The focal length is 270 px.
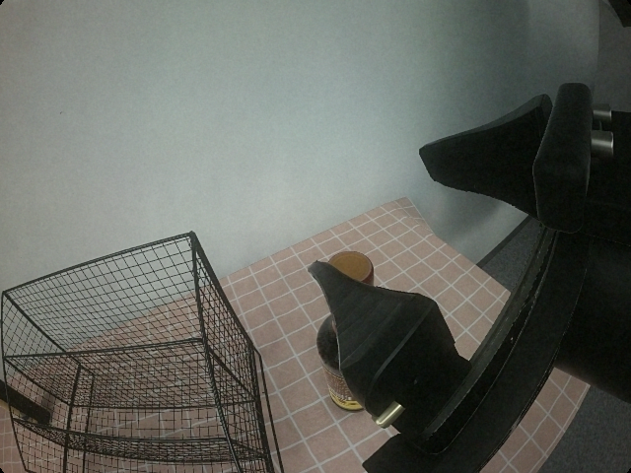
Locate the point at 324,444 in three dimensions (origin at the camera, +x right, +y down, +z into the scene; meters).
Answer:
(0.011, 0.251, 0.257)

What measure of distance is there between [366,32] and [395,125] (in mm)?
207

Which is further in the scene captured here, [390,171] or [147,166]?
[390,171]

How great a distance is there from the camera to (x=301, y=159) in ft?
1.48

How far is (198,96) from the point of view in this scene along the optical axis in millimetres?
314

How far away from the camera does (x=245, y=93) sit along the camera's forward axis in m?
0.34

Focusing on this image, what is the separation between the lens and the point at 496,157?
8.9 centimetres

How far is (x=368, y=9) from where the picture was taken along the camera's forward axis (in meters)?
0.34

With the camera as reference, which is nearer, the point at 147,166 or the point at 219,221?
the point at 147,166

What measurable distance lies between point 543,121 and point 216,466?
1.393ft

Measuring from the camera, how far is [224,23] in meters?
0.27

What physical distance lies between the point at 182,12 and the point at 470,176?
0.38m

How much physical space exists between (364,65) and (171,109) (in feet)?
1.08

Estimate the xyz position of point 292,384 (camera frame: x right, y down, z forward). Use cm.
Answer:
(-3.1, 20.1, 32.6)

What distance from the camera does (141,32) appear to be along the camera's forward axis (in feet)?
0.73

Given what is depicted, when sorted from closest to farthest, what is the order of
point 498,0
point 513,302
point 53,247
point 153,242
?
point 513,302 → point 153,242 → point 53,247 → point 498,0

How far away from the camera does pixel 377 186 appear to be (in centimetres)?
58.0
